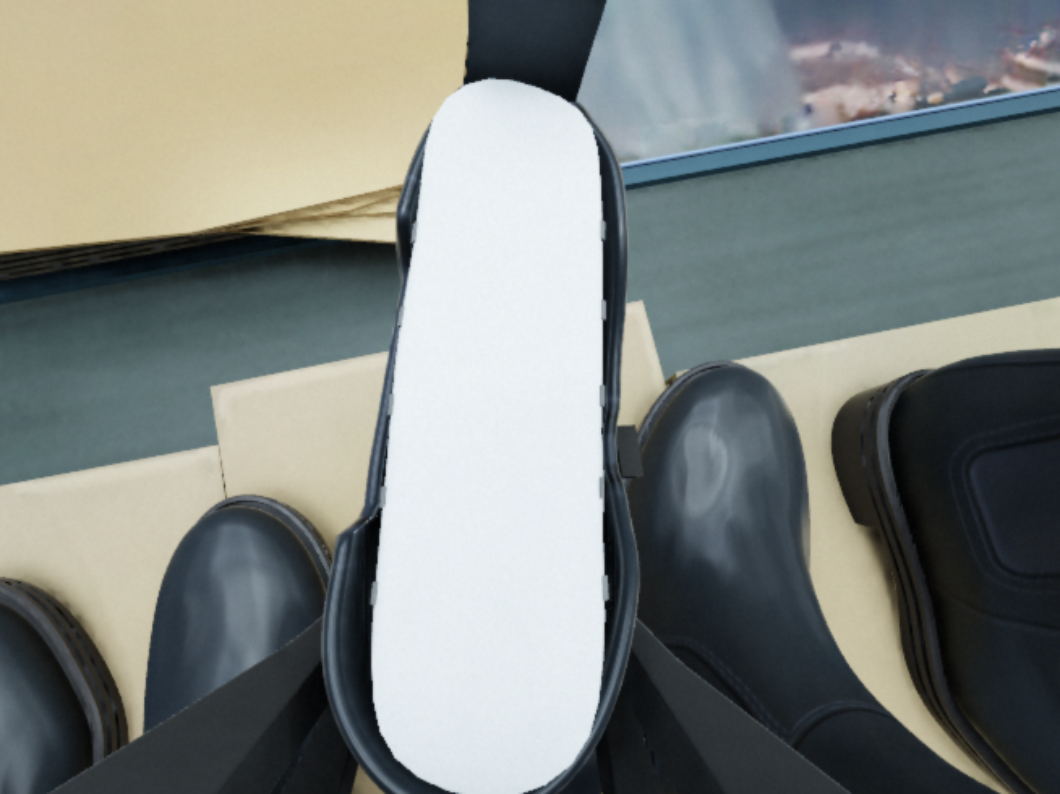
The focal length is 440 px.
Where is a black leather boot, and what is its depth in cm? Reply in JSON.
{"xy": [480, 587], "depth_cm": 5.6}
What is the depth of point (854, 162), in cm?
41.9
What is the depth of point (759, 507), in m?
0.19
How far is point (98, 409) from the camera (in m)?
0.38
